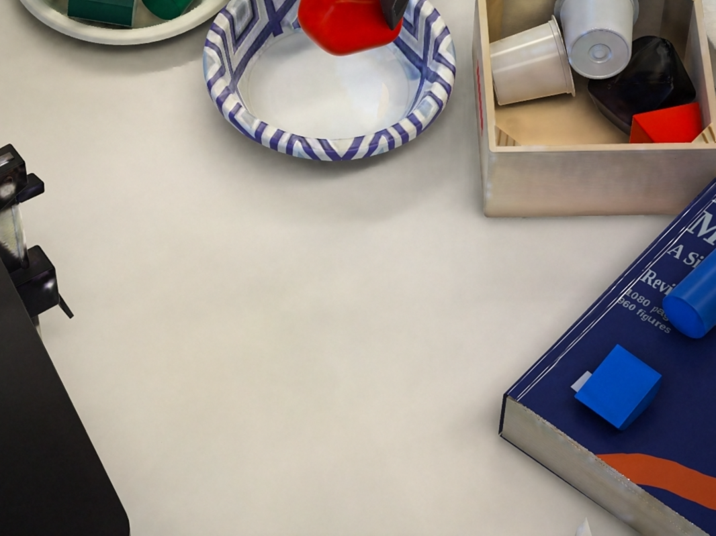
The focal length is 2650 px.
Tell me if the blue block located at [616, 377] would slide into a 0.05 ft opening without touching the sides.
no

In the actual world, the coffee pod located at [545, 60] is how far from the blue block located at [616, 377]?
0.8 ft

